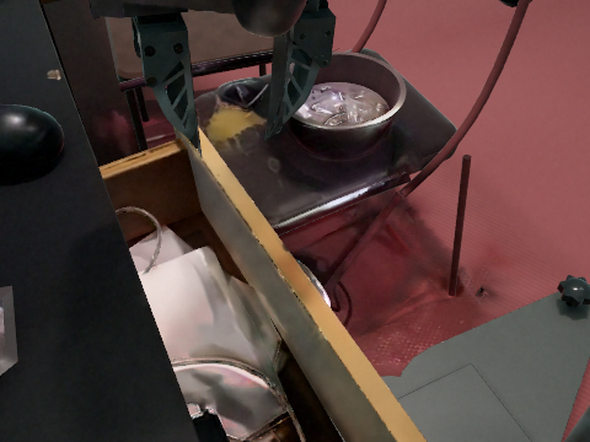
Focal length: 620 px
### What is the direct line distance between the black mouse located at (27, 145) and the spot at pixel (424, 441)?
308 millimetres

### Report the depth value at the round metal container located at (352, 63).
1058 millimetres

### Find the distance between the black mouse located at (27, 145) and the camera.
401 millimetres

### What's the distance to the spot at pixel (241, 391) from the camera position?
472 millimetres

### Q: distance between the spot at pixel (462, 182) and the round metal container located at (352, 63)?
285 millimetres

### how far is the spot at pixel (255, 437) from the spot at pixel (246, 47) in real life
968 millimetres

### What distance is the spot at pixel (255, 437) from the camera at?
450 millimetres

### Can you measure the spot at pixel (239, 225) to the spot at pixel (241, 391)?
130 millimetres

